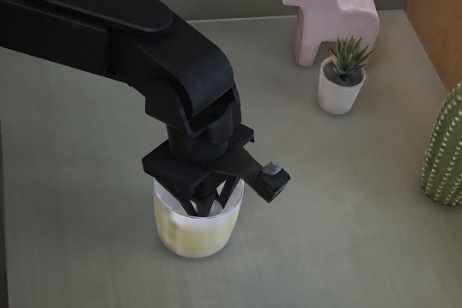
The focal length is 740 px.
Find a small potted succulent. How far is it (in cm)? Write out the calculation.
Pixel: (339, 94)
Edges: (320, 67), (364, 80)
Apparent size = sqrt((364 - 320)**2 + (80 - 67)**2) = 46 px
Actual size ~ 6.0 cm
Distance = focal length * actual size / apparent size = 740 * 6.0 / 46 = 96.5 cm
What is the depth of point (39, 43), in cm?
67.3
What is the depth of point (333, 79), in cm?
96.9
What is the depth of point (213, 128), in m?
0.693
